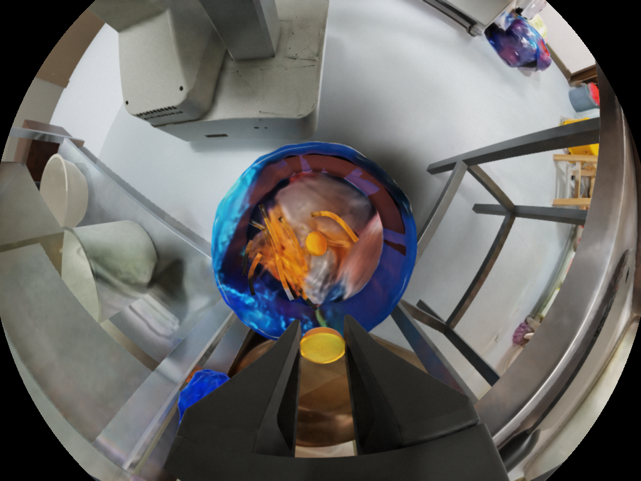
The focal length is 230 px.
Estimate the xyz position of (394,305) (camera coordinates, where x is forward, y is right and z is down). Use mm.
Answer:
(388, 135, 118)

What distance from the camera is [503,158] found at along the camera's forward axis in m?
0.37

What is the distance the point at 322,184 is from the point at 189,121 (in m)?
0.40

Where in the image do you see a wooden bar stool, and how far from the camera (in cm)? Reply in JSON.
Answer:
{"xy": [571, 201], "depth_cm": 63.0}

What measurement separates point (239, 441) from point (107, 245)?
668 mm

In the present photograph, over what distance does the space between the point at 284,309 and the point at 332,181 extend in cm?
28.3

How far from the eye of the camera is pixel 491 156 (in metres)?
0.40

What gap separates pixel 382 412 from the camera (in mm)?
42

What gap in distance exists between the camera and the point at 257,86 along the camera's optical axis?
461mm

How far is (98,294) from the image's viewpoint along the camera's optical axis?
344 millimetres

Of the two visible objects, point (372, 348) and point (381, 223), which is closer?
point (372, 348)

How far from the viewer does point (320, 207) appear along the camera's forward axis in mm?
445

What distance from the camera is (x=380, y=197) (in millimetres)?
426

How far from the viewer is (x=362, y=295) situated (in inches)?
19.26

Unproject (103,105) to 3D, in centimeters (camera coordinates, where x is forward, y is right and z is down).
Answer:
(64.8, -115.3, -71.7)

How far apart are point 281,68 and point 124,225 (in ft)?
2.14

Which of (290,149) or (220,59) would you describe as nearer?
(290,149)

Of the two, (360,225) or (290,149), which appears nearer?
(290,149)
